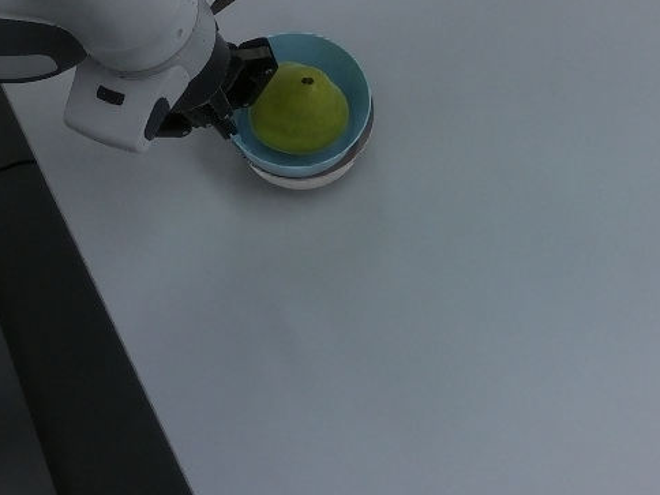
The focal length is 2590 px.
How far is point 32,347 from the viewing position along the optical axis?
2.84 m

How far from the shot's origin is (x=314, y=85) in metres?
1.98

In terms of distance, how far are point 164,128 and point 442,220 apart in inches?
9.76

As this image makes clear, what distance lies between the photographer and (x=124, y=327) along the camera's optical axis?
6.675 ft

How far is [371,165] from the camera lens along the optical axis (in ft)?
6.84

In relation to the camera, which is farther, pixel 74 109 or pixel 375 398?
pixel 375 398

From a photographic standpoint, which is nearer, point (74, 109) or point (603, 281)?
point (74, 109)

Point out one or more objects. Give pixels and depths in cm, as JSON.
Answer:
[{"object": "green pear", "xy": [311, 104], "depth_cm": 198.8}]

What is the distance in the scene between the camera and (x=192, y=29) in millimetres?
1799

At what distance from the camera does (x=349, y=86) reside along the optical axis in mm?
2064

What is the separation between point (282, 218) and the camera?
206.9cm

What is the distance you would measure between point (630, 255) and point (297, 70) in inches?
12.01

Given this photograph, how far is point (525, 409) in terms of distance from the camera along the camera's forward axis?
6.575 ft

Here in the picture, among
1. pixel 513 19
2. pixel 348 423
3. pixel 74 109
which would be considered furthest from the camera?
pixel 513 19

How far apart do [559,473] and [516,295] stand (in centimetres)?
15.0

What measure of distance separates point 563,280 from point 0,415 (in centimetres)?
93.4

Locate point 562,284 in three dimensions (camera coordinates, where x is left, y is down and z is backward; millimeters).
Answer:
(-184, 29, -2044)

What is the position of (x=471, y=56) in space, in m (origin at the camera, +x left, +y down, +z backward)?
(-0.116, -0.157, -2.123)
